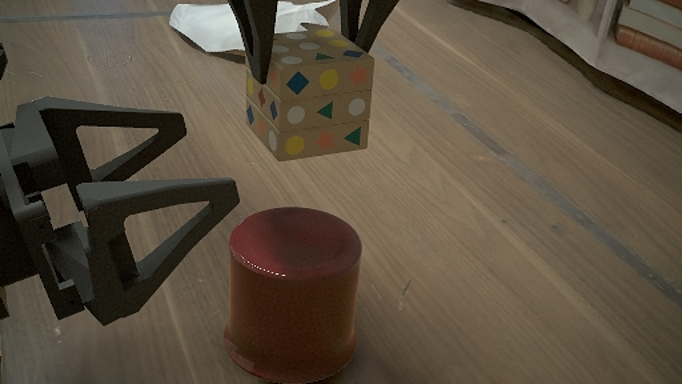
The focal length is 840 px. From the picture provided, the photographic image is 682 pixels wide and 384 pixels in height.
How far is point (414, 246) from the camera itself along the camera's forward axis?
667mm

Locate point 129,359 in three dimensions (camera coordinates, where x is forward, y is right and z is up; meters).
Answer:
(0.527, -0.133, -0.105)

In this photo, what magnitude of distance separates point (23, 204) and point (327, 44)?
0.195 meters

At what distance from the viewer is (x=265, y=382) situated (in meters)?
0.519

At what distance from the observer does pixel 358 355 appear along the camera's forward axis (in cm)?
54.7

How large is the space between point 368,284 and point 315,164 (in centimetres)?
19.0

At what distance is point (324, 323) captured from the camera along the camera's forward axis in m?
0.504

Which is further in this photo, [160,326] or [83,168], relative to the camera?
[160,326]

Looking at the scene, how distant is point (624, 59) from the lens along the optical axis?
942 millimetres

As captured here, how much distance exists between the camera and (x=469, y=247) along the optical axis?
0.672 m

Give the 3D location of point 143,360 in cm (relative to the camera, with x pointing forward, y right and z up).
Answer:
(52.7, -12.5, -10.6)

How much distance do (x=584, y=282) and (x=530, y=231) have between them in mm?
75

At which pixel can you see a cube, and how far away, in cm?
(287, 118), 46.0 cm

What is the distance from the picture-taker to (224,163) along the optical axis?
765 mm

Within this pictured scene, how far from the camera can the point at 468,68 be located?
1027 millimetres

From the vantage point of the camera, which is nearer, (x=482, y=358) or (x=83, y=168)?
(x=83, y=168)

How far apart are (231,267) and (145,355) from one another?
8.4 cm

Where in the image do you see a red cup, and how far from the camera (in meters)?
(303,292), 0.487 meters

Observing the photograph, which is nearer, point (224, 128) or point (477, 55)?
point (224, 128)
